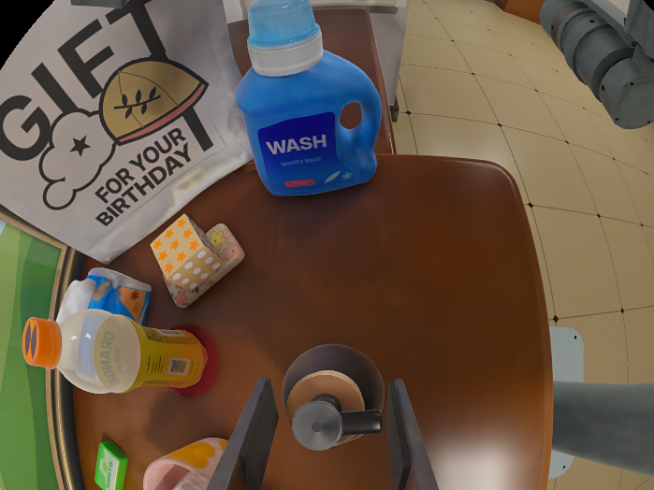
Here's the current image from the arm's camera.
From the current fingertip position, the blue detergent bottle located at (314, 79) is reached by moving 1.9 centimeters left, 20.3 centimeters up and 12.8 centimeters forward.
For the TCP to aim directly at the small patterned cube, the required in-plane correction is 16.6 centimeters left and 6.0 centimeters up.
Lining the jaws up with the patterned flat case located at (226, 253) requires a translation of 13.6 centimeters left and 3.5 centimeters up.
To be in line with the surface at (201, 93), the fingertips should slide 15.5 centimeters left.
The left-right offset of the surface at (301, 91) with respect to the end effector is 3.1 centimeters left.
The dark brown pump bottle located at (330, 368) sits 2.7 centimeters from the gripper's fingertips.
The left/right displacement of the surface at (295, 55) relative to the tool tip is 3.2 centimeters left.
